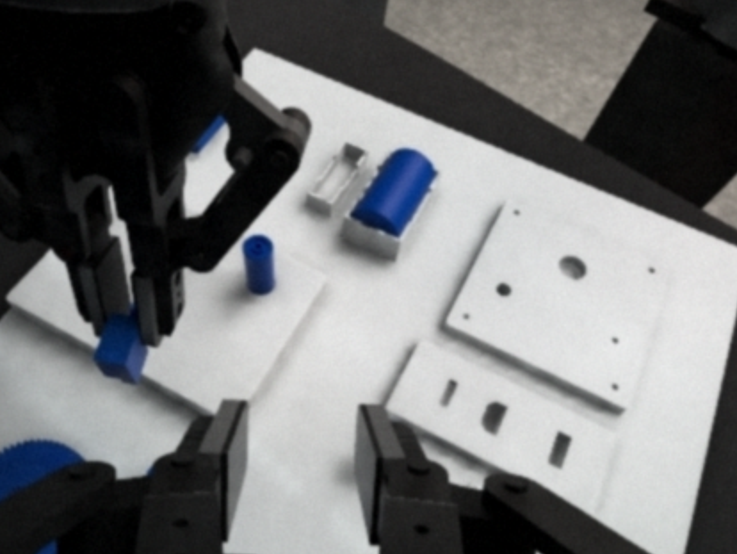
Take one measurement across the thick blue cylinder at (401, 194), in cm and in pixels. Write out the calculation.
True size ≈ 3.3 cm
Edge pixels: (375, 178), (419, 206)
Apparent size = √((419 − 375)² + (206 − 178)²) = 52 px
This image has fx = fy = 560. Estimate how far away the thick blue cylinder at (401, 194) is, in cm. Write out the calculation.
Depth = focal length × true size / apparent size = 560 × 3.3 / 52 = 35.5 cm
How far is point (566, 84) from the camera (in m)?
1.626
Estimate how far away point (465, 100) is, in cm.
43.7
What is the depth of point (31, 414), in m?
0.300
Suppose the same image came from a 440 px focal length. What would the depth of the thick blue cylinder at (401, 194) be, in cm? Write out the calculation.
Depth = focal length × true size / apparent size = 440 × 3.3 / 52 = 27.9 cm
